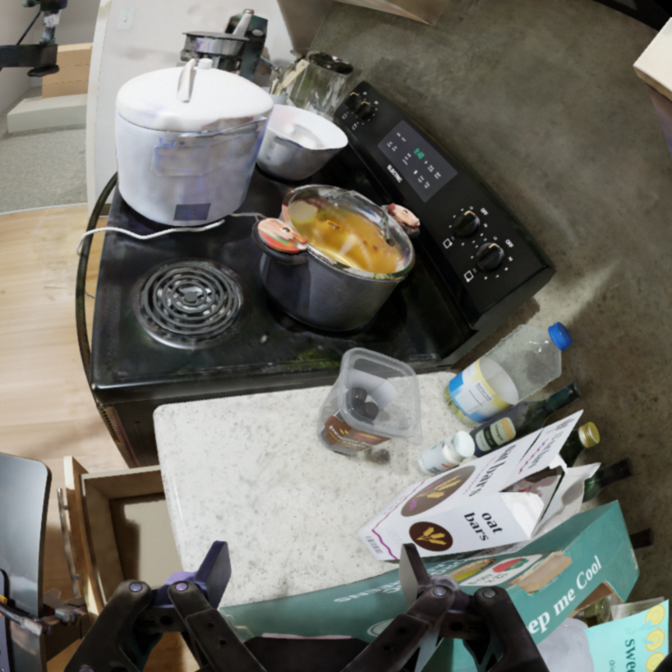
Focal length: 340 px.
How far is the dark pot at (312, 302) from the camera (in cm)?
53.0
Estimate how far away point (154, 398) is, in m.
0.42
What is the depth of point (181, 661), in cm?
82.3
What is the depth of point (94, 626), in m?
0.07
